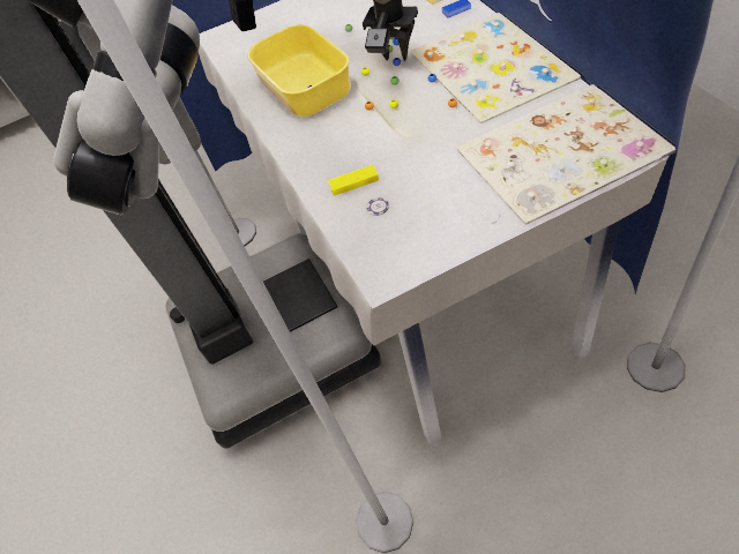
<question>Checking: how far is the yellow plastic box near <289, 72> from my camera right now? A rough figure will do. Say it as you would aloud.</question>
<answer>One hundred thirty-six centimetres</answer>
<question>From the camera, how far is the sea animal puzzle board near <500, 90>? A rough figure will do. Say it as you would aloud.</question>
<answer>One hundred nineteen centimetres</answer>
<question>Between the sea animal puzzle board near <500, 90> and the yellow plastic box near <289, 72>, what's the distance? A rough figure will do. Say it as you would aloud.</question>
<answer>Forty-eight centimetres</answer>
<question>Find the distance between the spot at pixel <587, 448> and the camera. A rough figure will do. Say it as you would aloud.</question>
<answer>One hundred forty-eight centimetres</answer>
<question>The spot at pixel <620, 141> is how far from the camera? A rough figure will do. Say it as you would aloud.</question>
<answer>One hundred five centimetres</answer>
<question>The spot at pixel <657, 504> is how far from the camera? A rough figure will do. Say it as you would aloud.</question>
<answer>One hundred thirty-eight centimetres</answer>
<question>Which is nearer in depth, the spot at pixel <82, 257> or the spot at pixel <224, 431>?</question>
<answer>The spot at pixel <224, 431></answer>
